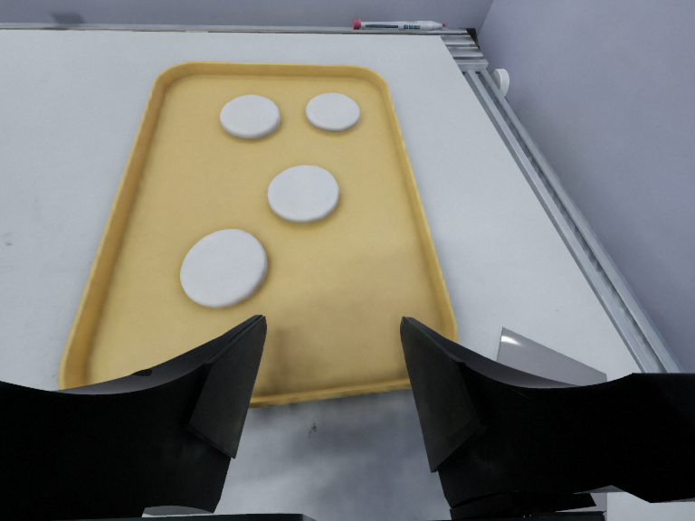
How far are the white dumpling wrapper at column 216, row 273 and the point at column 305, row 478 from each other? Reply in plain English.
That's roughly 5.0 inches.
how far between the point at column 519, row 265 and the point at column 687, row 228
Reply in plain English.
5.4 inches or so.
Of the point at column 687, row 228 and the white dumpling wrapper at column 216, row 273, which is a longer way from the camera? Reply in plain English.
That would be the point at column 687, row 228.
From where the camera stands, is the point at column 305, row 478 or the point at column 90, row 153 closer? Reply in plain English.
Closer: the point at column 305, row 478
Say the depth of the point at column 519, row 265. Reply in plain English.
Estimated at 8.2 inches.
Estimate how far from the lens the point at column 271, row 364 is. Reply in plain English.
It's roughly 6.2 inches from the lens.
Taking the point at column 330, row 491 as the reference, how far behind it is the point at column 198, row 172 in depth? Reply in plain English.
Depth difference is 3.1 inches.
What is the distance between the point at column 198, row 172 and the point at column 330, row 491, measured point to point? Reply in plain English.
~9.4 inches
